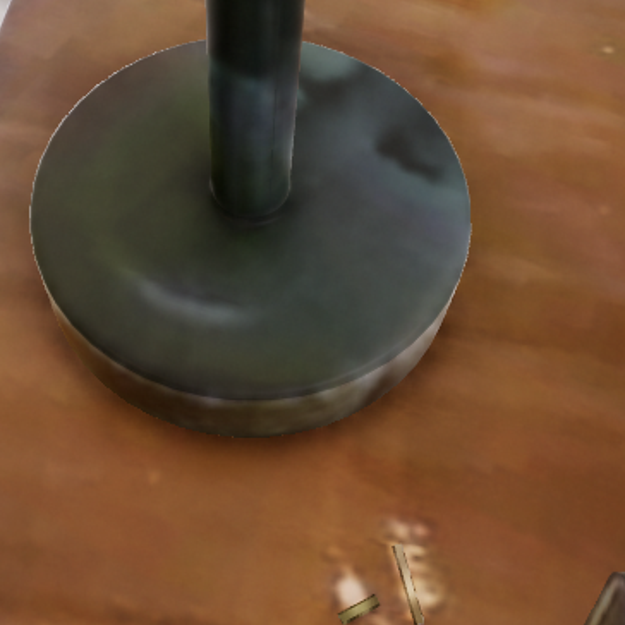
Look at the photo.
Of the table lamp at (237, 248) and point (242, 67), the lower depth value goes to point (242, 67).
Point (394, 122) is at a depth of 12.6 inches.
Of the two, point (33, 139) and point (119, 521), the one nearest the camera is point (119, 521).
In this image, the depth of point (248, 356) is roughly 10.7 inches.
